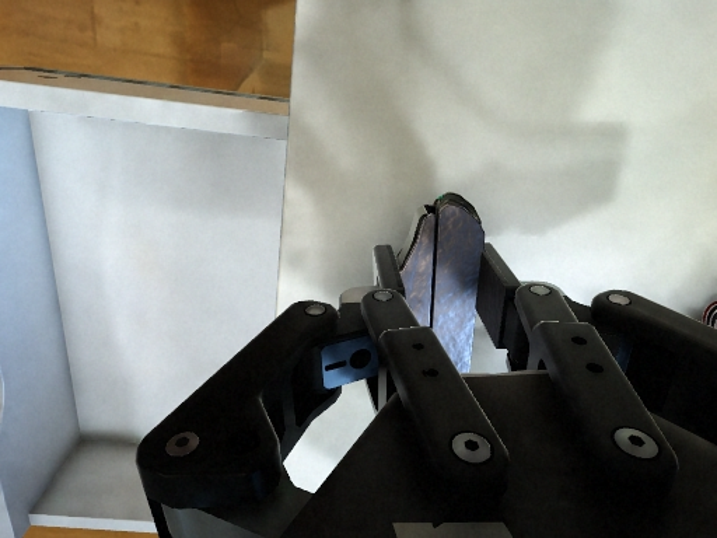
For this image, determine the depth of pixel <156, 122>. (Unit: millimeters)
230 mm
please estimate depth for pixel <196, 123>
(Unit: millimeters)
231 mm
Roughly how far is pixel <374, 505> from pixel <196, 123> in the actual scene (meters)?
0.213 m
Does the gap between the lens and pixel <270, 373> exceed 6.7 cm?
yes
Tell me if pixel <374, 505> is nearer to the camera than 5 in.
yes
